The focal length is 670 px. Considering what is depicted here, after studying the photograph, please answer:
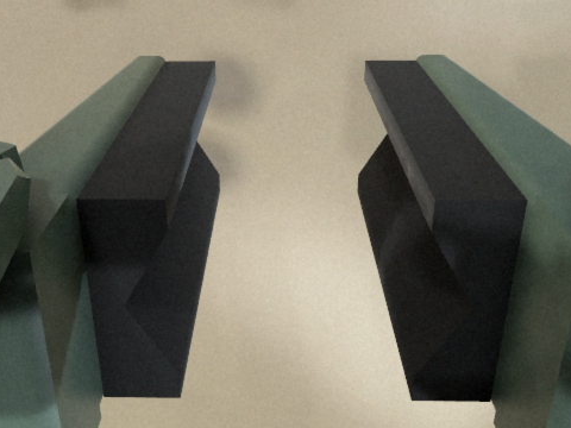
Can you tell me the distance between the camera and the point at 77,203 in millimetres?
56

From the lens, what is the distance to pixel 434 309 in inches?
2.62

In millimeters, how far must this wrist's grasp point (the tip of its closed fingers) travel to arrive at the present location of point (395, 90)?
22

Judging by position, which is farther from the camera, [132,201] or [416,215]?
[416,215]

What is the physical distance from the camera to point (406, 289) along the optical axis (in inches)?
2.91

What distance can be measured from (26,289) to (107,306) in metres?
0.015

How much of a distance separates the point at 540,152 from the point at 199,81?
1.78 inches

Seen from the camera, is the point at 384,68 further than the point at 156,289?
Yes

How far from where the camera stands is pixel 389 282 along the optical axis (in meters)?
0.079

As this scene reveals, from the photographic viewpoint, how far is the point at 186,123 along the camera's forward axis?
74 millimetres

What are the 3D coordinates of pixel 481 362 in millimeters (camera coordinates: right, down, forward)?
(18, 14, 63)

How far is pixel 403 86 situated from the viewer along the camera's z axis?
0.287ft

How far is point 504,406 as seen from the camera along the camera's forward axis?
6.1 cm

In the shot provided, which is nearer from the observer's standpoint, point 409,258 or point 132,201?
point 132,201

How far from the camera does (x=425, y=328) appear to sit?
6.6 cm

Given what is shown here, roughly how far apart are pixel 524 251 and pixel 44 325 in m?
0.039

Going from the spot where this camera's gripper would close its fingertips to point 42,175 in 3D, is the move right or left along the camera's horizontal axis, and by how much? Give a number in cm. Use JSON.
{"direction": "left", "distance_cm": 2.2}

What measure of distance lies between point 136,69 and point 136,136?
0.083ft

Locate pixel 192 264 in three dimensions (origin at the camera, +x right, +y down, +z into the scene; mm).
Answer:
(-11, 6, 79)

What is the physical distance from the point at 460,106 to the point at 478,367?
0.030 meters

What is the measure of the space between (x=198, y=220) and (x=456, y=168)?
38 millimetres

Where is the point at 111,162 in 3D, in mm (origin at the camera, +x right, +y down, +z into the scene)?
(-16, -5, 63)

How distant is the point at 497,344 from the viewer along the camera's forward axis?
0.204ft

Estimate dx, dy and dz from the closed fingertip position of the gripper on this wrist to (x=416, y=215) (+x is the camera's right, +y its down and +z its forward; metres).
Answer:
(0.015, 0.013, -0.023)
